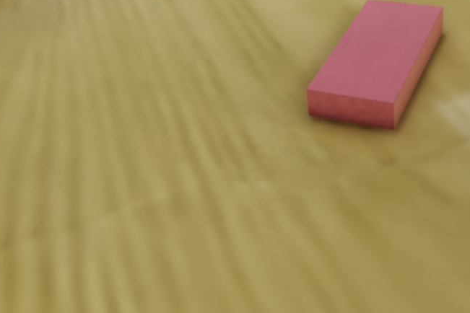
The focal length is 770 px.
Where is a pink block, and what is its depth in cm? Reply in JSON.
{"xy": [372, 46], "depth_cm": 18.5}
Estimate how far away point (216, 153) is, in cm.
16.9
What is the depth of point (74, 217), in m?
0.157
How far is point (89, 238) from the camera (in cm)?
15.1
